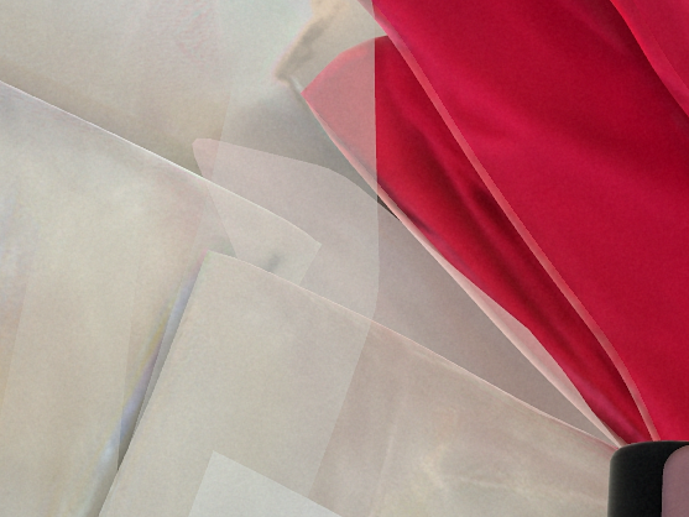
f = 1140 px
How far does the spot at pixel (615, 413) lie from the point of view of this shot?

0.315m.

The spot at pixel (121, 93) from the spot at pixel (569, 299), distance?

0.164m.

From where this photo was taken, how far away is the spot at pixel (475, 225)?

0.331m.

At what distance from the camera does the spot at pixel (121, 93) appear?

0.378m.

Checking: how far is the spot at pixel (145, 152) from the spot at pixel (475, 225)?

0.098m.

